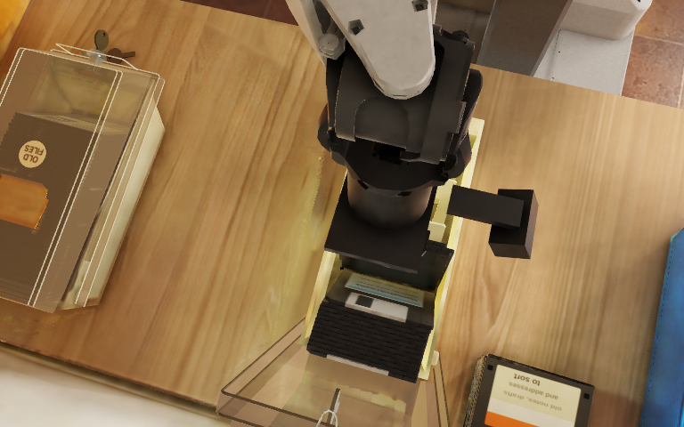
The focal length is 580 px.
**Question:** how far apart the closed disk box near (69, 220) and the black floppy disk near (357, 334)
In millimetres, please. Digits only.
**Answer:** 268

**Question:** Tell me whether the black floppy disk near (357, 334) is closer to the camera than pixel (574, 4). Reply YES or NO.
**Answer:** YES

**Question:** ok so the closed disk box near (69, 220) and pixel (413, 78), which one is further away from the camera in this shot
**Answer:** closed disk box near (69, 220)

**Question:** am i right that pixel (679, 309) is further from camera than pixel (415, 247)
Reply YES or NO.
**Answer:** YES

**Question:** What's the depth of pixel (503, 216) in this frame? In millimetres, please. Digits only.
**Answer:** 384

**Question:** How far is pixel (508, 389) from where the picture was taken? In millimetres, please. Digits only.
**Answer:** 497

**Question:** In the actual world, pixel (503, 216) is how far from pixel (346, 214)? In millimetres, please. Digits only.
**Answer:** 105

